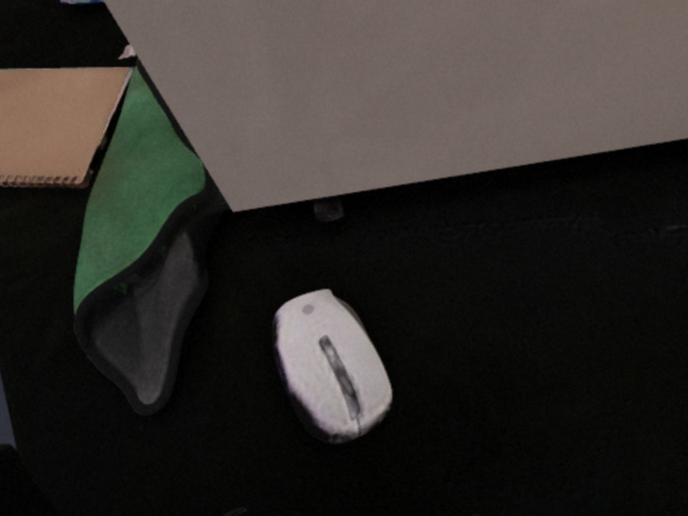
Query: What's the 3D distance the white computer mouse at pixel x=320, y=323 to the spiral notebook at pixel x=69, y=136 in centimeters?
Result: 32
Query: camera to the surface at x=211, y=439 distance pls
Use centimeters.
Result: 27
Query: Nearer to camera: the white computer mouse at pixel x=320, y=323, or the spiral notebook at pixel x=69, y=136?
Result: white computer mouse
